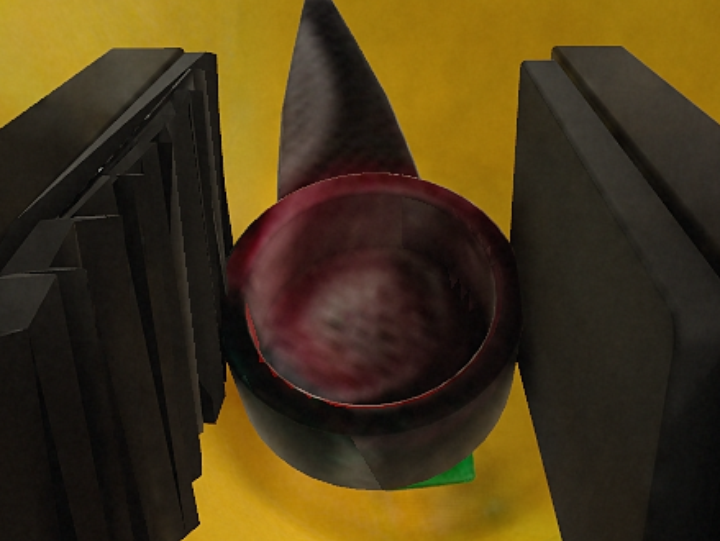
further back: the spot at pixel [483, 305] or the spot at pixel [102, 348] ... The spot at pixel [483, 305].
the spot at pixel [448, 269] camera distance ... 9 cm.
depth reading for the spot at pixel [296, 228] ... 8 cm.
the spot at pixel [417, 207] z distance from camera ... 8 cm.
